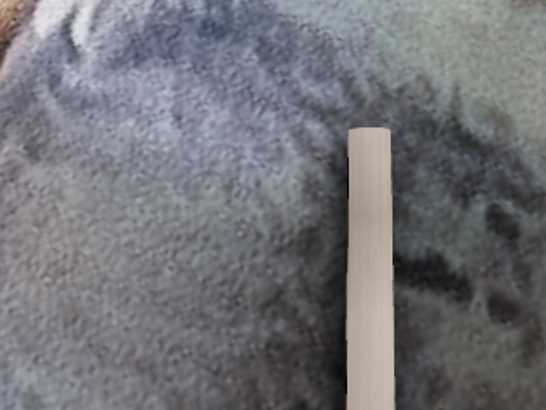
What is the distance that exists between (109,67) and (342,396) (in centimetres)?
12.2

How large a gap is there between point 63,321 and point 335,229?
7.9 centimetres

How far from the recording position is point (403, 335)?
0.118 meters

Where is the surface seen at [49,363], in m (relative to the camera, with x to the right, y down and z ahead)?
(-0.057, 0.042, 0.141)

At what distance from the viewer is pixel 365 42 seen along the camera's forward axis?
0.452 feet

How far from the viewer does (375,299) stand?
114 mm

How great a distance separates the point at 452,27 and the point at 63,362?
0.483 ft

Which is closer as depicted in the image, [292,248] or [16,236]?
[292,248]

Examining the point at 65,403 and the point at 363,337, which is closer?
the point at 363,337

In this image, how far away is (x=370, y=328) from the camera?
112 millimetres

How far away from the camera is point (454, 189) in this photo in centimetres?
12.1

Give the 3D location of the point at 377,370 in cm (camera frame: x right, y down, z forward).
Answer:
(2.6, 4.0, 11.0)

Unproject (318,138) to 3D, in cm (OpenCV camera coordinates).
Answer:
(1.4, -2.0, 13.5)

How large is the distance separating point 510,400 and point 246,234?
0.271ft

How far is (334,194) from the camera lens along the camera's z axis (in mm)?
130

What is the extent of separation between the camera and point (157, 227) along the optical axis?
0.142 m

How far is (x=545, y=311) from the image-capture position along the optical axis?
109 mm

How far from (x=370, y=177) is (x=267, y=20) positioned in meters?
0.065

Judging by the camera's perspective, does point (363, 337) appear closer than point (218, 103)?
Yes

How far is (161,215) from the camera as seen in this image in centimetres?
14.2
